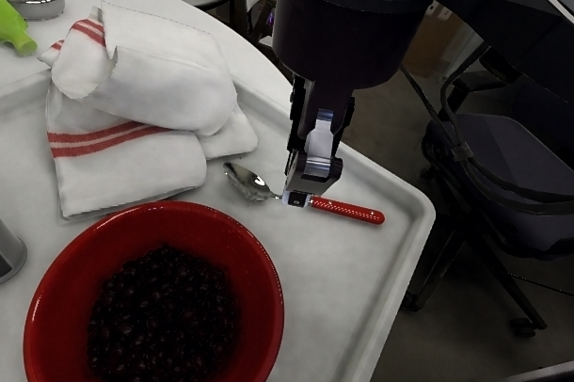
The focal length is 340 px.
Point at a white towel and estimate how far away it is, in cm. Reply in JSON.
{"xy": [160, 119], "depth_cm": 34.5}
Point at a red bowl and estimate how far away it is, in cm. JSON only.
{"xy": [101, 247], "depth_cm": 25.2}
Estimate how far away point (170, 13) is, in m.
0.585
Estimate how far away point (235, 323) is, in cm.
27.2
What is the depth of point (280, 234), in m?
0.343
